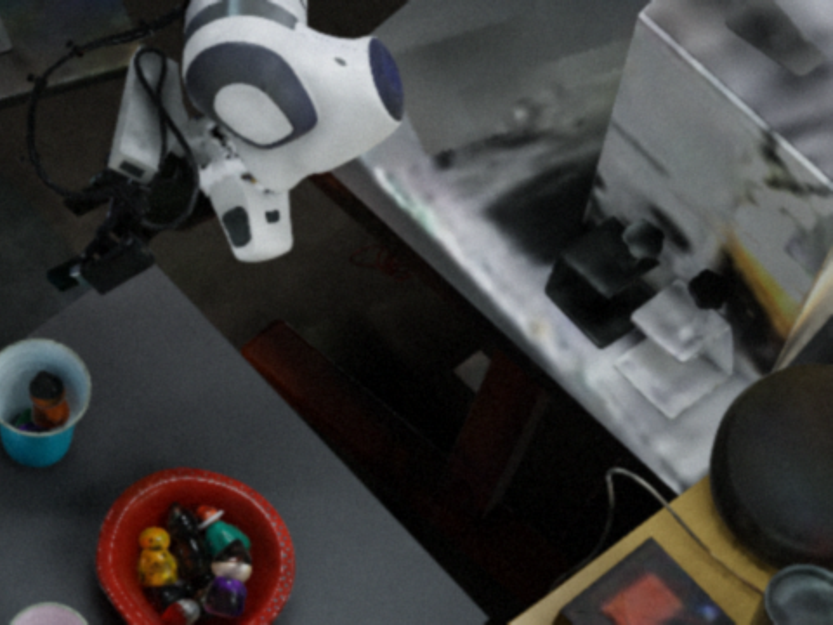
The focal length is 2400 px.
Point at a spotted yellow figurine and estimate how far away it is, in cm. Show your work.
Location: (153, 566)
Edge pixels: (157, 527), (157, 586)
Size in pixels = 586 - 527 = 59 px
Actual size ~ 5.3 cm
Depth = focal length * actual size / size in pixels = 2400 * 5.3 / 59 = 215.6 cm
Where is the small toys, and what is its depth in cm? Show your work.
Location: (238, 563)
Edge pixels: (222, 615), (237, 538)
Size in pixels = sqrt((237 - 222)**2 + (615 - 538)**2) = 78 px
Actual size ~ 7.1 cm
Depth = focal length * actual size / size in pixels = 2400 * 7.1 / 78 = 218.5 cm
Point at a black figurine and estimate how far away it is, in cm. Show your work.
Location: (186, 546)
Edge pixels: (174, 502), (198, 574)
Size in pixels = sqrt((198 - 174)**2 + (574 - 502)**2) = 76 px
Actual size ~ 7.1 cm
Depth = focal length * actual size / size in pixels = 2400 * 7.1 / 76 = 224.2 cm
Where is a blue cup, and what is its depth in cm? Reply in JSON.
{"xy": [11, 379], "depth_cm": 221.6}
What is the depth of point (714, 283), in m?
2.351
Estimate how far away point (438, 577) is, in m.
2.247
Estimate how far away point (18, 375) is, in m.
2.221
